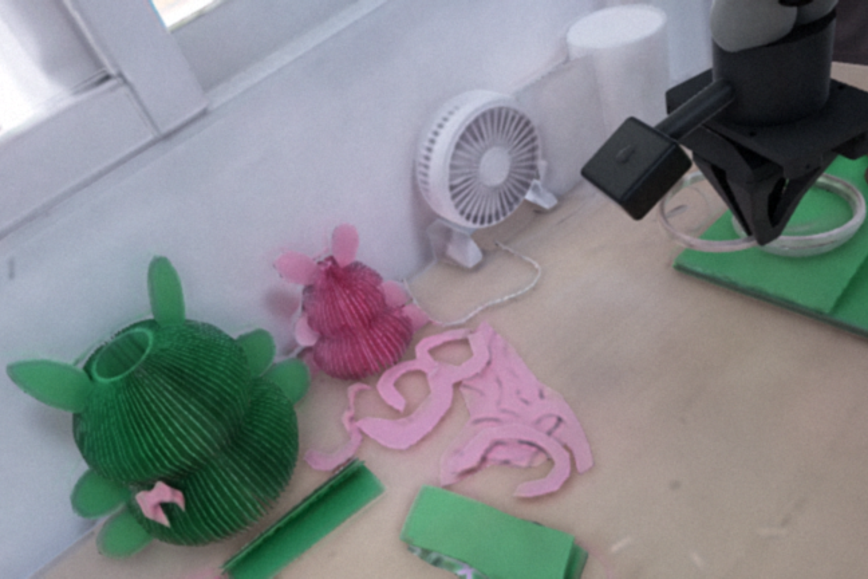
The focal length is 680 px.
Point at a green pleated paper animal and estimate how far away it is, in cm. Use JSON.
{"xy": [158, 414], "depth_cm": 40.3}
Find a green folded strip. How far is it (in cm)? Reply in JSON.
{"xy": [343, 496], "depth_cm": 45.9}
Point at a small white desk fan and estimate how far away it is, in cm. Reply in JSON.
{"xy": [486, 165], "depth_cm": 55.7}
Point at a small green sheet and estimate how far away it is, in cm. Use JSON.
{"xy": [837, 267], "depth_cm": 46.4}
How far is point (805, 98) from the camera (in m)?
0.345
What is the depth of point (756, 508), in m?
0.375
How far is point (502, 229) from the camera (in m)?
0.617
